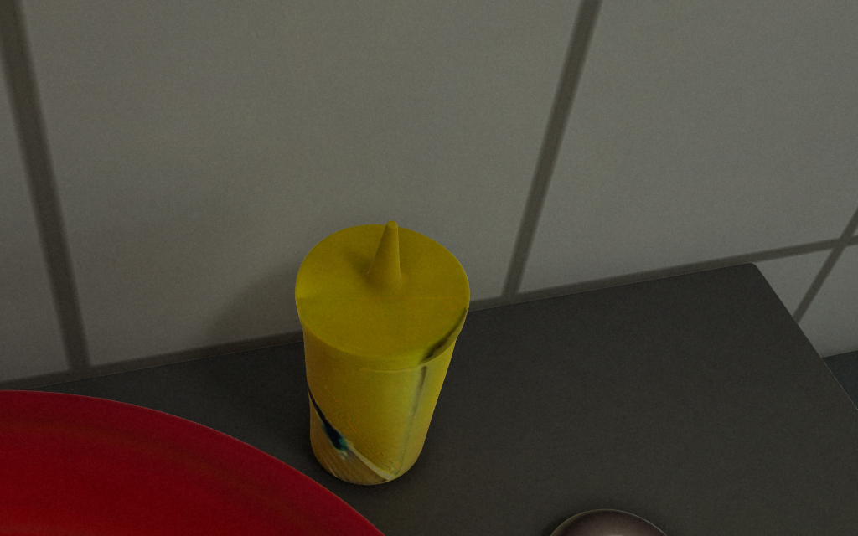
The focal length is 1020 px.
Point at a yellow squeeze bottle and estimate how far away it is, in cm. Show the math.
Position in the image: (391, 412)
Endpoints: (310, 405), (433, 413)
Size in the image = √((433 - 310)² + (413 - 405)²) = 123 px
Physical size ≈ 6.0 cm
Distance from the camera = focal length · physical size / size in the image = 1020 · 6.0 / 123 = 49.8 cm
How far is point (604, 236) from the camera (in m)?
0.61
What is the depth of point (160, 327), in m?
0.54
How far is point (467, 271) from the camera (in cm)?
59.0
